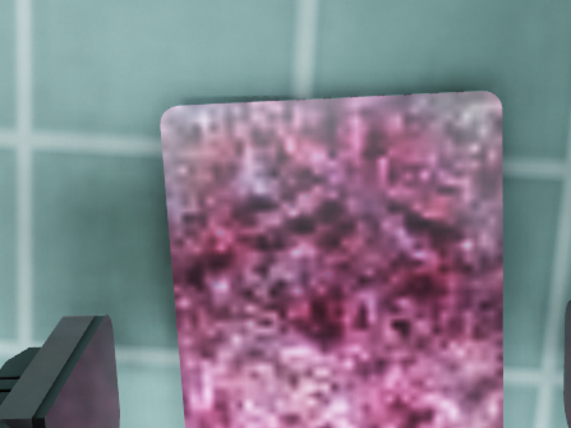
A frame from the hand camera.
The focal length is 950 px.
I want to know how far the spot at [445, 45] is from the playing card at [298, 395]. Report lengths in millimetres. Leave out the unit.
67
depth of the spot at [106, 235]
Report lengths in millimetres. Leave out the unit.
166
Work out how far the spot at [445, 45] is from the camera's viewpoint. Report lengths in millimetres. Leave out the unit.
156
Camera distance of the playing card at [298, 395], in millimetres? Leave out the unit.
171
